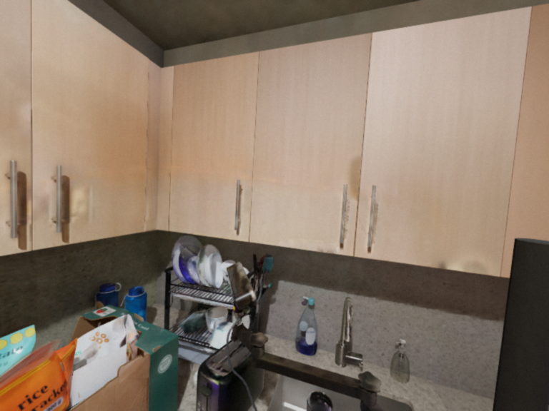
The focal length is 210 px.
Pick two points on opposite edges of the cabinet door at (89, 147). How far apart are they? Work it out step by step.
Physical size ≈ 77.0 cm
Edges: (89, 16), (90, 241)
Size in pixels = √((90 − 89)² + (241 − 16)²) = 225 px
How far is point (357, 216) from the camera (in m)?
0.746
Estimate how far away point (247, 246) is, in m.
1.214
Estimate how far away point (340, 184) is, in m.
0.761
